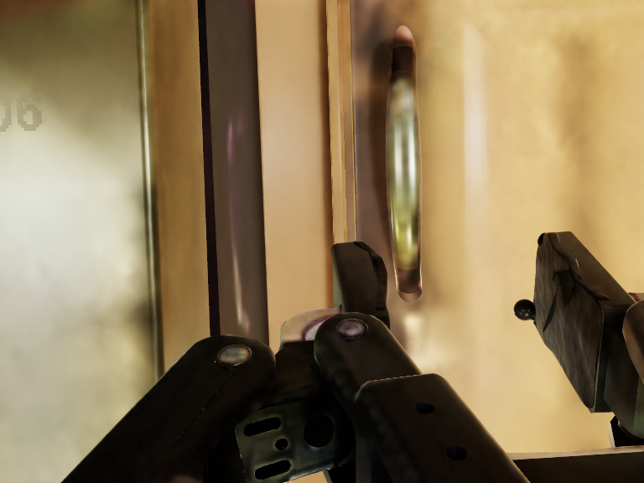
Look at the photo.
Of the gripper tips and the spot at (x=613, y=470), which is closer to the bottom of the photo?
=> the spot at (x=613, y=470)
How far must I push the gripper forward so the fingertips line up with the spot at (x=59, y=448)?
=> 0.8 inches
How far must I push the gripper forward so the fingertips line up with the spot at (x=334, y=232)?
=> 3.9 inches
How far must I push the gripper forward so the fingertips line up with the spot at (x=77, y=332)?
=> 1.1 inches
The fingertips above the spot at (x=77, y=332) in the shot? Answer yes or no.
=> yes
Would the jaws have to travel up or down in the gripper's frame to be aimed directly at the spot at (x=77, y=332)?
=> down
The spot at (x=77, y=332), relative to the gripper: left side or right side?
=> left
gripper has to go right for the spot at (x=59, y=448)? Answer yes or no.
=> no
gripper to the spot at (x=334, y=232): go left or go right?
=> left
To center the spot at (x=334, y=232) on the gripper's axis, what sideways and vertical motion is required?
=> left 0.8 inches, down 1.1 inches
